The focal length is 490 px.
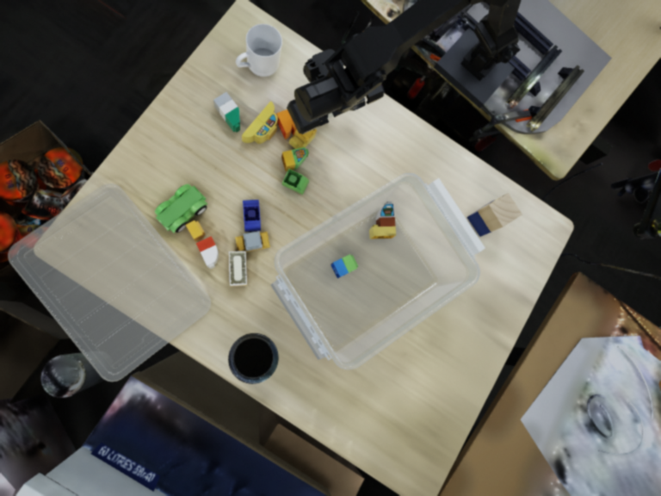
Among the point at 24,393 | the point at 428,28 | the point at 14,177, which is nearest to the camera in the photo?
the point at 428,28

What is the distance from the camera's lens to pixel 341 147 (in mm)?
1047

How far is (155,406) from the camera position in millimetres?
988

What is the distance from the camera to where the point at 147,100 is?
1.86m

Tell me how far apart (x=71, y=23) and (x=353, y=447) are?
72.35 inches

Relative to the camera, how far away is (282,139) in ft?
3.38

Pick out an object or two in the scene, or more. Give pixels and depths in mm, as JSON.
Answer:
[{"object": "toy block", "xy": [387, 227], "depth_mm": 995}, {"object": "clear box lid", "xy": [126, 254], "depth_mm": 938}, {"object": "clear storage box", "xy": [362, 322], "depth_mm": 987}, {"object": "long yellow block", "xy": [262, 123], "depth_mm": 994}, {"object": "white mug", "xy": [267, 60], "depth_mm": 979}]

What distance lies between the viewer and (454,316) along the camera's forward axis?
1024mm

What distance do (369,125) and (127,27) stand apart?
52.15 inches

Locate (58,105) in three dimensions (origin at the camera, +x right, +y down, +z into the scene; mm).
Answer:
(-995, -522, 1802)

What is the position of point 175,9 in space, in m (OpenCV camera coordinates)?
(-0.609, -0.937, 1.930)

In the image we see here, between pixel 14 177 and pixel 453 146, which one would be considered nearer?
pixel 453 146

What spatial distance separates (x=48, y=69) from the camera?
1817mm

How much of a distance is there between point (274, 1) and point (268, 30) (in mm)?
1161

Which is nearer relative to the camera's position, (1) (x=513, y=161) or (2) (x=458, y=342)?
(2) (x=458, y=342)

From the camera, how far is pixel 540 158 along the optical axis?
1.14 metres

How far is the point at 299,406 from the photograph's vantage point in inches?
37.20

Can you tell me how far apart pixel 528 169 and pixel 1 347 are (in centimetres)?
209.0
